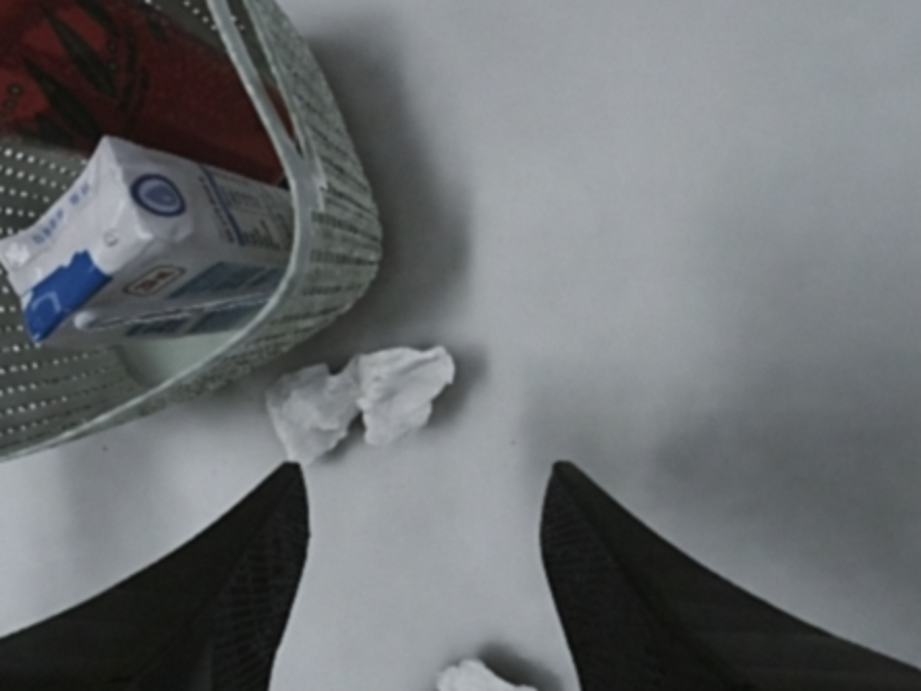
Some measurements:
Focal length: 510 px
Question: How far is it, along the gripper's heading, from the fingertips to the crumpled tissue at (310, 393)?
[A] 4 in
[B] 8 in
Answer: A

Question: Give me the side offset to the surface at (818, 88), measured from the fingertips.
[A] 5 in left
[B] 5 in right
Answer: B

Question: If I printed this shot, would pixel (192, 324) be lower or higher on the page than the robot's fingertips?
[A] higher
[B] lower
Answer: A

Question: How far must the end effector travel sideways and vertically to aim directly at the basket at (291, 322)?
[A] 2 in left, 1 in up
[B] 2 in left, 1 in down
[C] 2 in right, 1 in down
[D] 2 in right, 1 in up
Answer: A

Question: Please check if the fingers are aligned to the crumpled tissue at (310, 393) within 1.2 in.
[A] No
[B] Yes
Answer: A

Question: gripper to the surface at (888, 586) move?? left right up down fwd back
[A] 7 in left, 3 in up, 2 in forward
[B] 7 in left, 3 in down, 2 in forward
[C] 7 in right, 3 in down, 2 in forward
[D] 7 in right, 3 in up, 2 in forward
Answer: C

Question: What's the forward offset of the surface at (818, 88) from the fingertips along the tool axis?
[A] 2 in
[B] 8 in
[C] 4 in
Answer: C

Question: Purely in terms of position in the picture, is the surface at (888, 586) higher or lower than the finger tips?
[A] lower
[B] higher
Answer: A

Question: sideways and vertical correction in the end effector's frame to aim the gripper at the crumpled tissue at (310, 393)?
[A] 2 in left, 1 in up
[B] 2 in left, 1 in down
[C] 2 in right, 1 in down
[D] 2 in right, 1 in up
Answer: B

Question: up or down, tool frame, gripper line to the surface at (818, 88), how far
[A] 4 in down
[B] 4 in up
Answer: B

